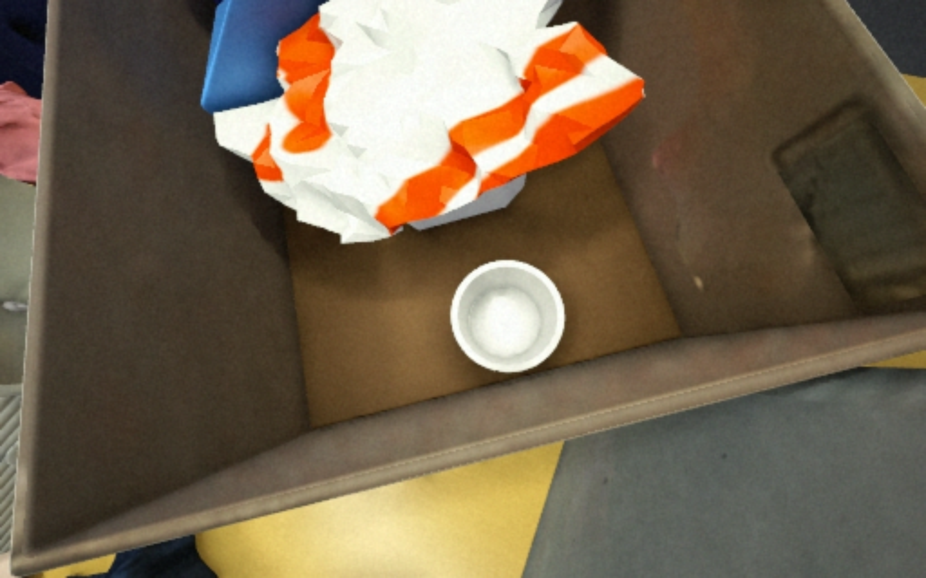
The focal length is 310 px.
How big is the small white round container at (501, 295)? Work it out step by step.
Real size ≈ 8.7 cm
Opposite edges: (450, 316), (563, 316)
Size in pixels = 563 - 450 = 113 px
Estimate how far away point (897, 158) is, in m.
0.12
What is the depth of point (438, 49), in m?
0.18
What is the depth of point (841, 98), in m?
0.13
